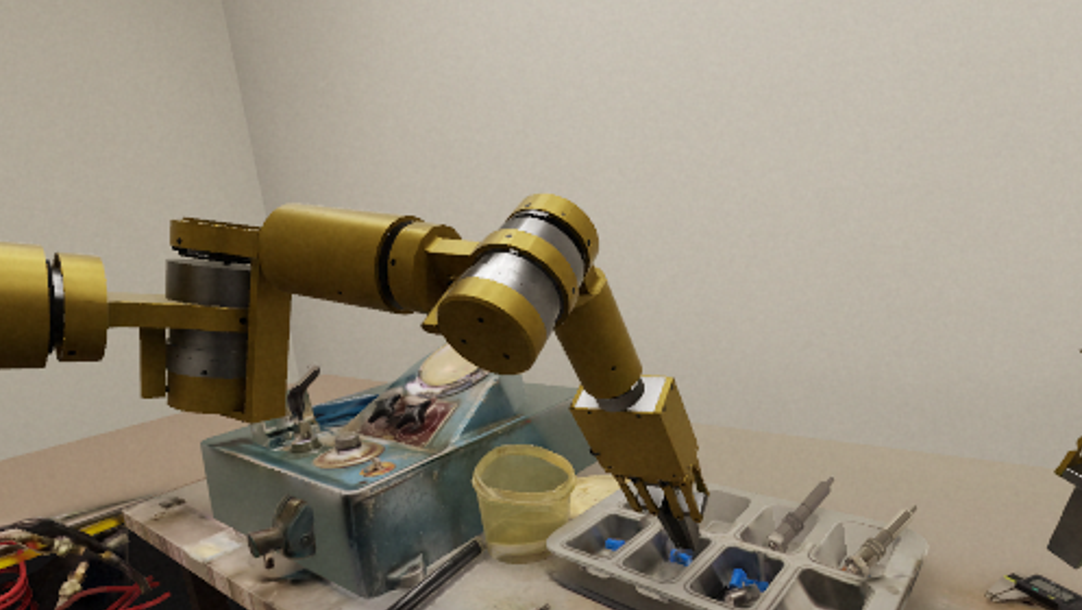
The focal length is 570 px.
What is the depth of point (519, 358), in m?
0.324
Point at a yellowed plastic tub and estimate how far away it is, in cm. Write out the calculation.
Pixel: (532, 513)
Edge pixels: (524, 444), (524, 563)
Apparent size = 563 − 444 = 119 px
Physical size ≈ 14.9 cm
Distance = focal length × physical size / apparent size = 570 × 14.9 / 119 = 71.4 cm
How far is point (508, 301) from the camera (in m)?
0.304
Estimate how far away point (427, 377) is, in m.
0.874
